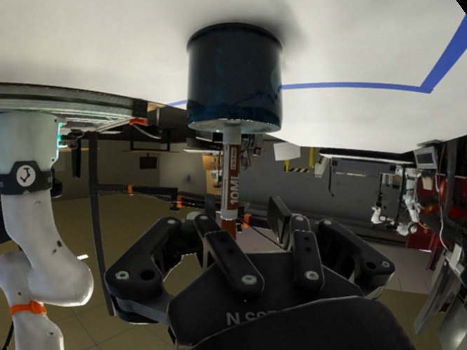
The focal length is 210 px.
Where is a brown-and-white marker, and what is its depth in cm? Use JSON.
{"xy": [235, 135], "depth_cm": 20.1}
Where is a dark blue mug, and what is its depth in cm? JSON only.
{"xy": [227, 78], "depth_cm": 15.9}
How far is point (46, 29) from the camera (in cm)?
11.9
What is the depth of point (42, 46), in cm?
14.6
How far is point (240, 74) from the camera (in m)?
0.16
